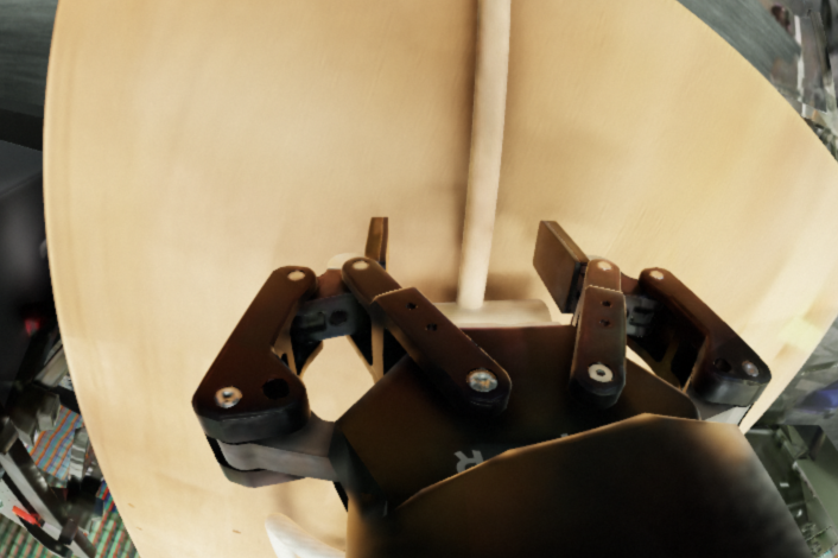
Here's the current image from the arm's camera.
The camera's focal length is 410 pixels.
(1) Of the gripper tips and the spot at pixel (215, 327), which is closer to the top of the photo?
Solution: the gripper tips
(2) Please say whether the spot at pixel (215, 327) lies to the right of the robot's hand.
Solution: no
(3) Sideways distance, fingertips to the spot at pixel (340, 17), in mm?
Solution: left: 50 millimetres
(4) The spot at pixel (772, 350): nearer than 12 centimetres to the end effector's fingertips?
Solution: no
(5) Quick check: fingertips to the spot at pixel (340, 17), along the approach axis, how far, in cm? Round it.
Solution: 1 centimetre
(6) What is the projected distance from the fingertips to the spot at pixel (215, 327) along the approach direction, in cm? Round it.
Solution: 1 centimetre
